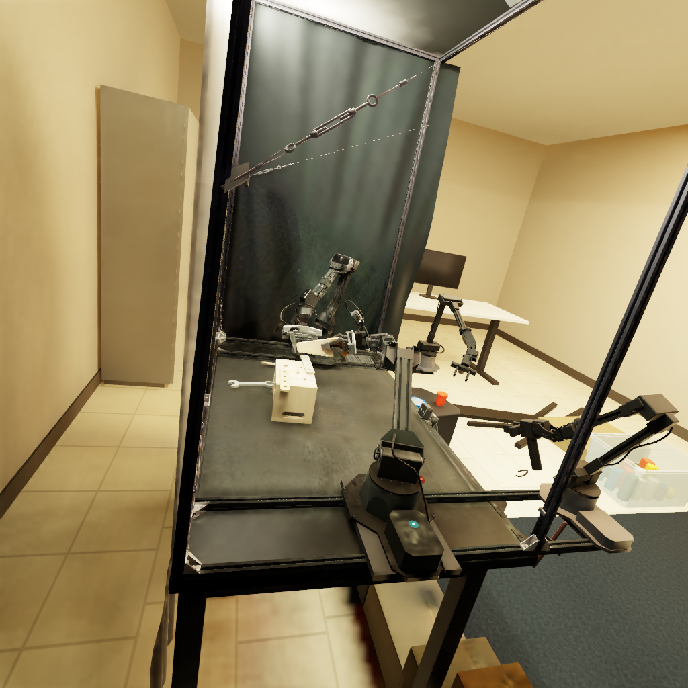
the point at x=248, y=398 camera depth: 133 centimeters
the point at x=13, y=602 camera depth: 131 centimeters
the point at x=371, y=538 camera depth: 81 centimeters
